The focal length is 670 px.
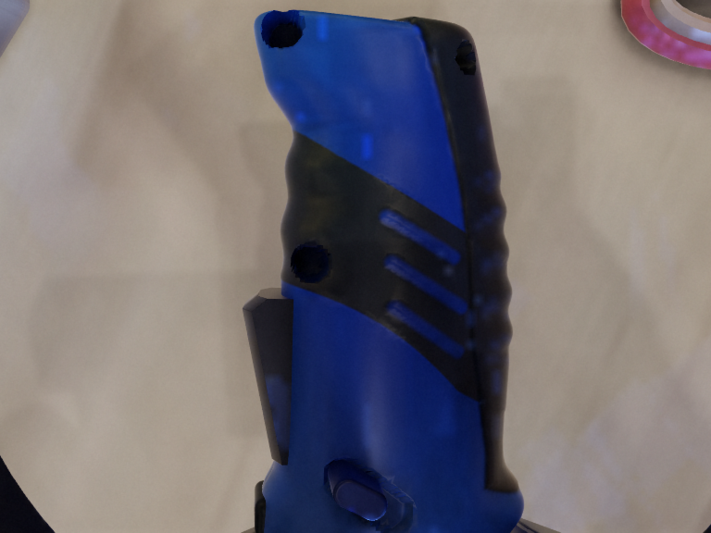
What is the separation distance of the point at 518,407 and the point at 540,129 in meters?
0.087

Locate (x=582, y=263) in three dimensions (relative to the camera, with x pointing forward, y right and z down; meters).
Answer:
(0.206, 0.070, -0.001)

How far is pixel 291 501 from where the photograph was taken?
13.0 cm

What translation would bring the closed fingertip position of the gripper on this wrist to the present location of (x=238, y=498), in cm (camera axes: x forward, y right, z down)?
(6.3, -4.5, 1.2)

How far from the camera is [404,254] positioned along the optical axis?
0.401 ft

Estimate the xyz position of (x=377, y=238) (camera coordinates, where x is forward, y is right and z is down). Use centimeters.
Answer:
(12.2, 0.4, -0.5)

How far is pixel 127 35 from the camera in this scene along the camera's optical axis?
20.7cm

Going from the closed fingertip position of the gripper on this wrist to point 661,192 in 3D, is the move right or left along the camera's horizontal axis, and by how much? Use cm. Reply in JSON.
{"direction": "right", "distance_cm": 8.7}

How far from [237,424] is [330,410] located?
10.1 centimetres

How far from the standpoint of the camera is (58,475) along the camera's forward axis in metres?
0.222

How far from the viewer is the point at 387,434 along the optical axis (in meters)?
0.124

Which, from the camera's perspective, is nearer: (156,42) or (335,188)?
(335,188)

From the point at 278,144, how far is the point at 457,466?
4.66 inches

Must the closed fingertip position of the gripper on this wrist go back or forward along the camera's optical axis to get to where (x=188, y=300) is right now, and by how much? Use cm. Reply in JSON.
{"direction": "forward", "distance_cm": 5.7}

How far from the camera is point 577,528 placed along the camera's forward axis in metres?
0.214

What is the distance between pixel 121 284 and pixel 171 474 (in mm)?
64

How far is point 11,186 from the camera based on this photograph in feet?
0.700

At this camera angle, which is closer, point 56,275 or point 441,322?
point 441,322

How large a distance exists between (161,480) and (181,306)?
58 millimetres

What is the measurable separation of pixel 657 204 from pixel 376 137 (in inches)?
4.76

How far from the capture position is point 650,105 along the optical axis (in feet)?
0.655

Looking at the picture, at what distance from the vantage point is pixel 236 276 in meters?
0.212

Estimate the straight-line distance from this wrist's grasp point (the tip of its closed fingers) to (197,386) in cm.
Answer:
8.6

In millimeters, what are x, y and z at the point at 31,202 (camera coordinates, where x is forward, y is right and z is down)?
(214, -101, -20)

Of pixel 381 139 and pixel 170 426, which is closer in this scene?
pixel 381 139
